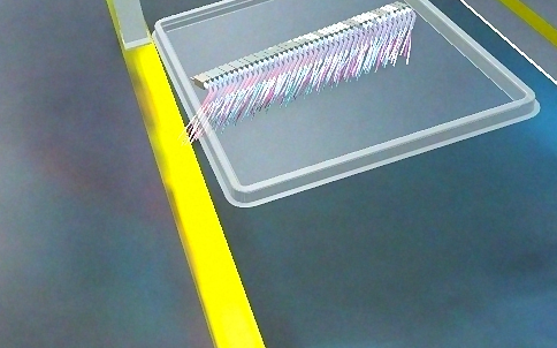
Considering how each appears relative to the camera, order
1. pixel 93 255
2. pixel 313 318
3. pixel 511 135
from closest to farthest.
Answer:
pixel 313 318 < pixel 93 255 < pixel 511 135

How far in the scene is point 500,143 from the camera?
0.734 m

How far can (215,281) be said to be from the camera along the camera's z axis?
62.3cm

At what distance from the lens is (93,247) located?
66.4 centimetres

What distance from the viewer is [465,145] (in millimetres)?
736

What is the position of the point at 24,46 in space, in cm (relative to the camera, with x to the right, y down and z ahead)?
(-38.1, -19.2, 96.3)

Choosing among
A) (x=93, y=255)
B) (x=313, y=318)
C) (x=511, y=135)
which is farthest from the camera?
(x=511, y=135)

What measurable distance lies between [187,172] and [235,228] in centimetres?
10.5

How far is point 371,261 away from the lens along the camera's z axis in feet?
2.070

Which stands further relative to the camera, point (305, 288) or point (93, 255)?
point (93, 255)

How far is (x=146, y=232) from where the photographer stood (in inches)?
26.56

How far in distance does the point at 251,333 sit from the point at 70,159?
1.093 ft

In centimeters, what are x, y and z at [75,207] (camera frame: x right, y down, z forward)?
(-22.5, 3.8, 70.8)

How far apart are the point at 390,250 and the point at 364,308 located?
7.1cm

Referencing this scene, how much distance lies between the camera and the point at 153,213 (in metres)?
0.693

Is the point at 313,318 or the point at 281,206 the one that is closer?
the point at 313,318

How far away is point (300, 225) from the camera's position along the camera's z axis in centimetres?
66.9

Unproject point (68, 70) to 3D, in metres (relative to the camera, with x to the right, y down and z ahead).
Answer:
(-0.295, -0.145, 0.905)

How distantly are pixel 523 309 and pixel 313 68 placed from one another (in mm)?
391

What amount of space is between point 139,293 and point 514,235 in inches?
13.90

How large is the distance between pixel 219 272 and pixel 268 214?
8.7 centimetres

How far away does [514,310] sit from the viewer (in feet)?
1.917

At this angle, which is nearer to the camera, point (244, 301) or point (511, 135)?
point (244, 301)
